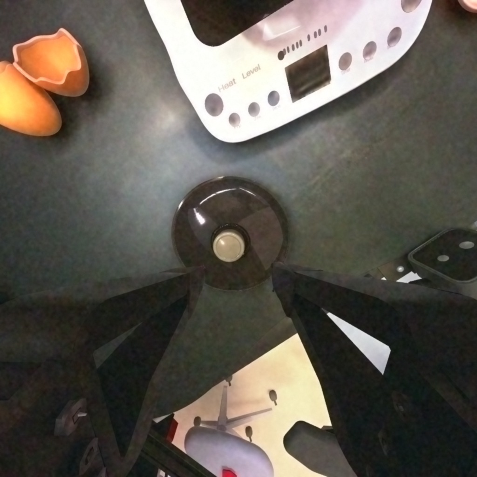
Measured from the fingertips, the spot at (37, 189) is 0.22 m away.
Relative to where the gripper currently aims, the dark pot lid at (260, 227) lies 0.02 m right and 0.01 m up.
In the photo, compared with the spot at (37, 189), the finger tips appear lower.
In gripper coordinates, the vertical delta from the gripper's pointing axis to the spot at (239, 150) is 0.08 m up.
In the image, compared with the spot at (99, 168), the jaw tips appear lower.
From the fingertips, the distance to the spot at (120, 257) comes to 0.15 m.
